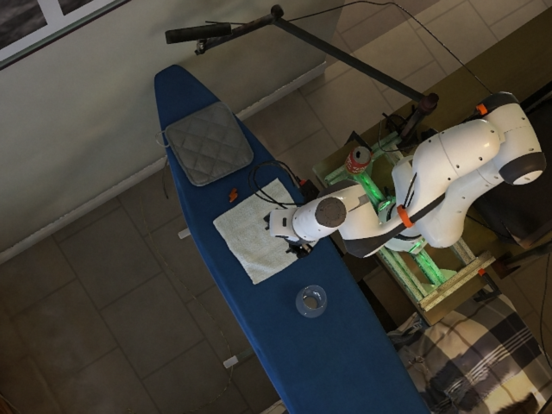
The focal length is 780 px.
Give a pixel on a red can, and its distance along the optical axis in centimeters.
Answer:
(359, 161), 228.7 centimeters

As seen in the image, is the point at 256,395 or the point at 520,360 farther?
the point at 256,395

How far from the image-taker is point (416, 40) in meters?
3.447

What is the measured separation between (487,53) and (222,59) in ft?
2.868

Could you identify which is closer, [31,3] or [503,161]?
[31,3]

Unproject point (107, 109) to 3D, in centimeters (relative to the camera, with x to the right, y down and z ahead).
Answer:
(-51.1, -29.7, 237.0)

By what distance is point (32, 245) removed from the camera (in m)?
3.104

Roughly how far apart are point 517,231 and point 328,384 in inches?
27.26

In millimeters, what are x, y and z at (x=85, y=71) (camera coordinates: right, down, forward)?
(-502, -358, 2062)

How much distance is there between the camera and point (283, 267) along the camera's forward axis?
225.2 centimetres

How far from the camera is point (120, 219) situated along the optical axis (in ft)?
10.362

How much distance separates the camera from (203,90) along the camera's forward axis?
235.5cm

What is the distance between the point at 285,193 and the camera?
90.72 inches

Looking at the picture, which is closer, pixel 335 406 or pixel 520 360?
pixel 335 406

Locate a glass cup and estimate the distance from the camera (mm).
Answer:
(316, 299), 2237 mm

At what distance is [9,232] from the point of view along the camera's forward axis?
284.1 cm

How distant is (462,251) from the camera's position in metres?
2.370

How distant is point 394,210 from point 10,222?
1395 mm

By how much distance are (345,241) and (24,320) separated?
171.2 centimetres
